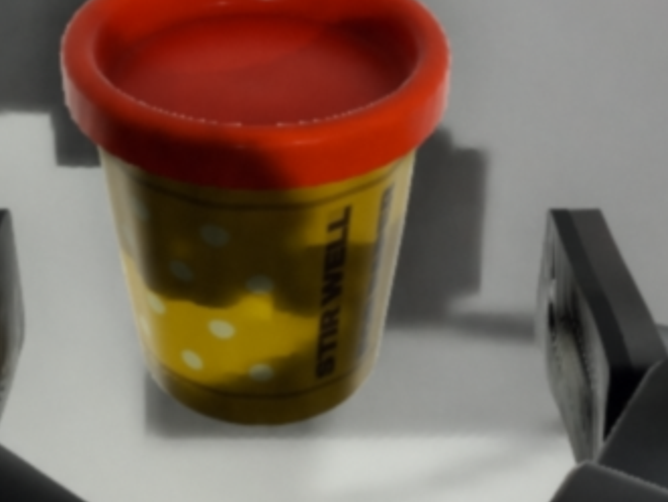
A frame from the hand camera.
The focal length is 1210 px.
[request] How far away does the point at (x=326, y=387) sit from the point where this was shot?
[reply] 6.9 inches.
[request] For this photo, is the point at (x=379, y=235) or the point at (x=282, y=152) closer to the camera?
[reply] The point at (x=282, y=152).
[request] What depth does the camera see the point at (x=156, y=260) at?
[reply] 6.3 inches.
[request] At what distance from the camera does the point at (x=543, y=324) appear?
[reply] 6.5 inches.
